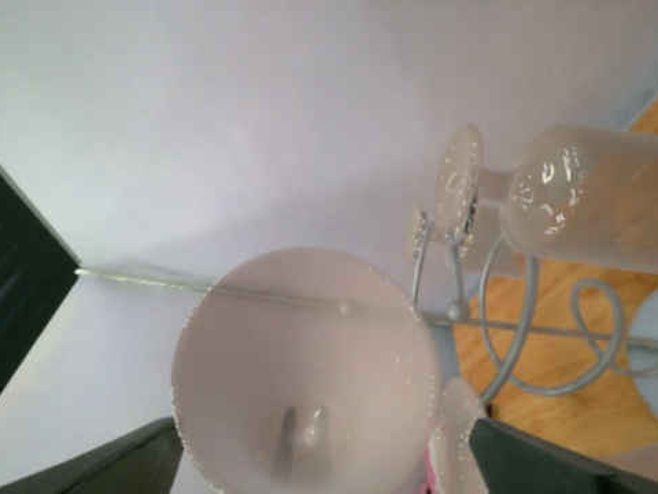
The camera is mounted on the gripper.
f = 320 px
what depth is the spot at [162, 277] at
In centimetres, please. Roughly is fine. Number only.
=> 79
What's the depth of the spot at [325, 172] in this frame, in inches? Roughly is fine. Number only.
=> 20
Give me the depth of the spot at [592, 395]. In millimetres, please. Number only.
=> 383
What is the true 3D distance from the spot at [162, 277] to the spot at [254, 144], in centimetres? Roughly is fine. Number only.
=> 50
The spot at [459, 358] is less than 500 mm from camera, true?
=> No
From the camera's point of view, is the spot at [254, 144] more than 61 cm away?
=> No
